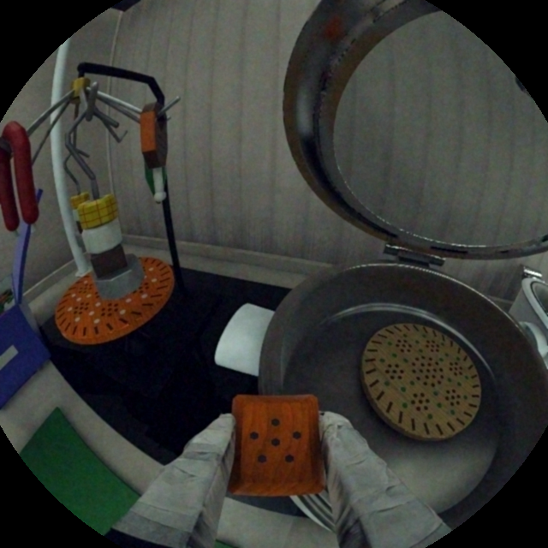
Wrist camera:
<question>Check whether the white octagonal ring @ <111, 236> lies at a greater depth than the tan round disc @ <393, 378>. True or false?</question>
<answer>false</answer>
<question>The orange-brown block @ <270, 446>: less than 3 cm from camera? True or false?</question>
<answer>false</answer>
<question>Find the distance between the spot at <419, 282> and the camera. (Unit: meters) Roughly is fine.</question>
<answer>The spot at <419, 282> lies at roughly 0.26 m from the camera.</answer>
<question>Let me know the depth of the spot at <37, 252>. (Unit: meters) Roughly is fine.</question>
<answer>The spot at <37, 252> has a depth from the camera of 0.34 m.</answer>
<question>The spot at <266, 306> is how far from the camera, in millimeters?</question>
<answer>The estimated depth of the spot at <266, 306> from the camera is 356 mm.</answer>
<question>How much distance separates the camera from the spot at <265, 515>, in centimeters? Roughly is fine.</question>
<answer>The spot at <265, 515> sits 10 cm from the camera.</answer>
